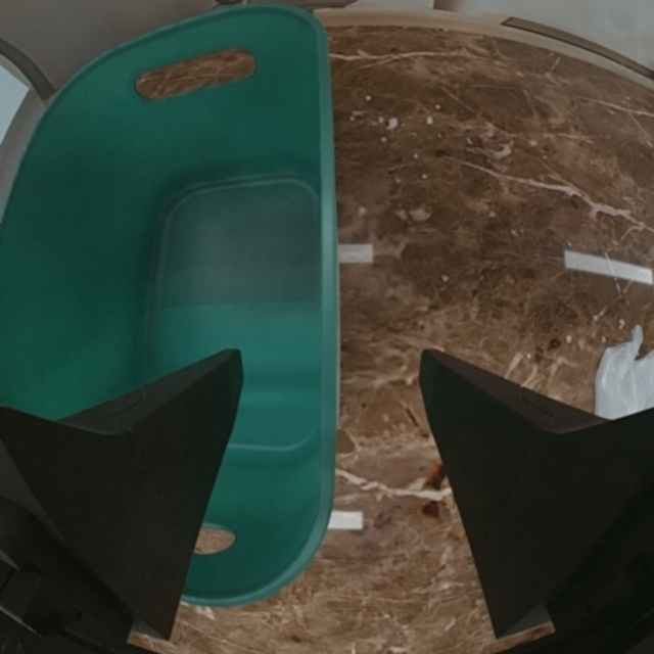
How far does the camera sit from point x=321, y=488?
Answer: 7.6 centimeters
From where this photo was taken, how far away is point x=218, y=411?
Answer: 7.4 centimeters
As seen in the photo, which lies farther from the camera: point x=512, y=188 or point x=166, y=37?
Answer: point x=512, y=188
